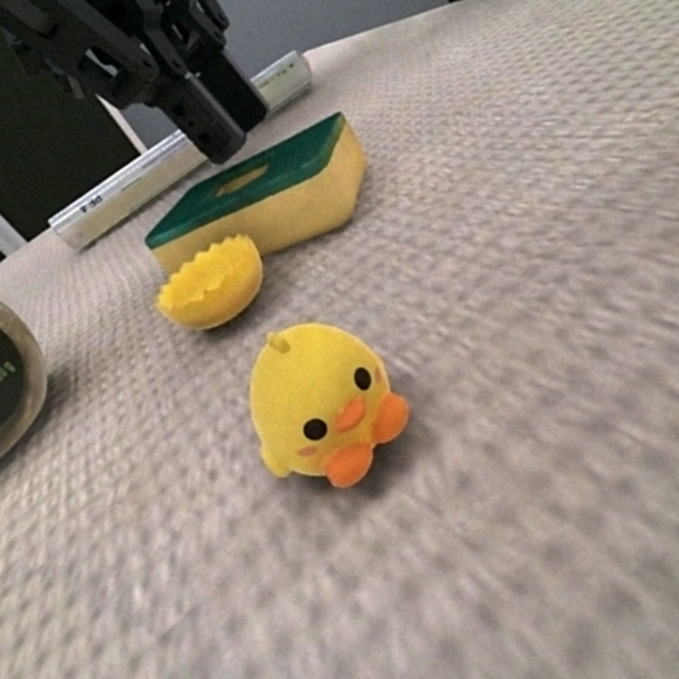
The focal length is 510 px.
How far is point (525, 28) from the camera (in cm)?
32.5
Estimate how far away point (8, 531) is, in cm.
17.9
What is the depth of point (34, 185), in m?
1.334
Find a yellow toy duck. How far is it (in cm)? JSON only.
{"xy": [296, 413], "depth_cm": 10.6}
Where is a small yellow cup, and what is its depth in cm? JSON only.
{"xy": [236, 278], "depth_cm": 19.6}
